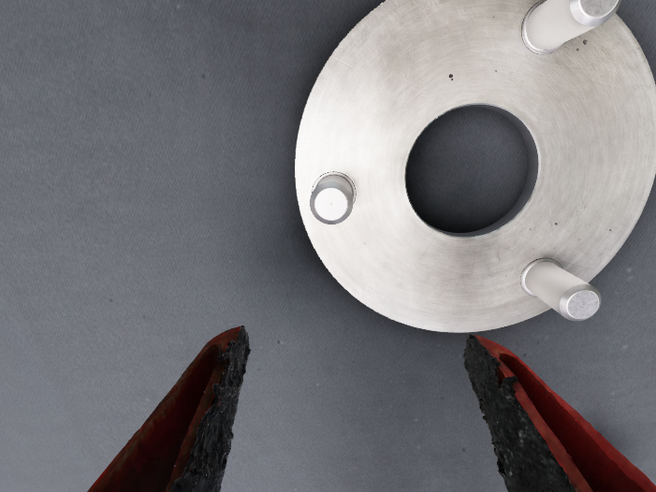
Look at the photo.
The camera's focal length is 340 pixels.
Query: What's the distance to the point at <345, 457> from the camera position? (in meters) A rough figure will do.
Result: 0.18
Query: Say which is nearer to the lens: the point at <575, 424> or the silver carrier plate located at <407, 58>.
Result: point at <575, 424>
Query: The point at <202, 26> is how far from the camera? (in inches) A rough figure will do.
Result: 5
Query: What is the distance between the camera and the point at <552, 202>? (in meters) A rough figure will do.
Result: 0.13
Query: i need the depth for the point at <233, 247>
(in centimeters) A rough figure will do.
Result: 15
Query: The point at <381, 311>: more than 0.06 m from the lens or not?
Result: yes
